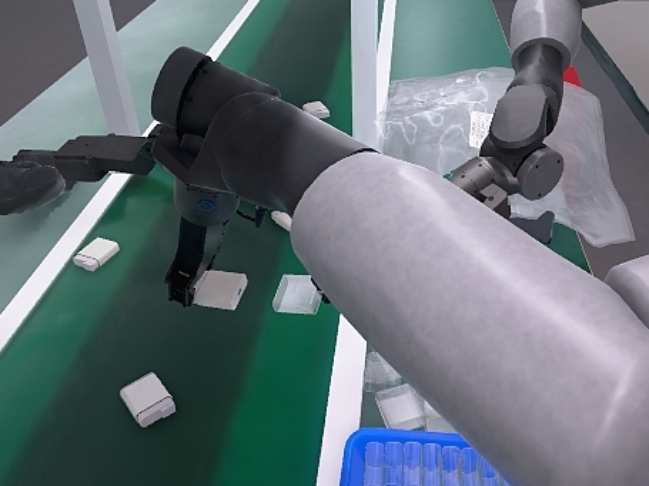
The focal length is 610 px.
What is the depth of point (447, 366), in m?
0.237
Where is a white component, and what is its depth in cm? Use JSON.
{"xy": [146, 415], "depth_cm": 64.3}
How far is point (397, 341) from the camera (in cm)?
25.6
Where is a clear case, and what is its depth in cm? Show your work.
Pixel: (287, 294)
Edges: (297, 313), (299, 275)
Span in pixels = √((299 - 297)² + (313 - 275)²) = 38 px
Physical span ≈ 4.1 cm
Distance = focal length × physical span / span in pixels = 610 × 4.1 / 38 = 65.8 cm
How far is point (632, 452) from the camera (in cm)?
19.7
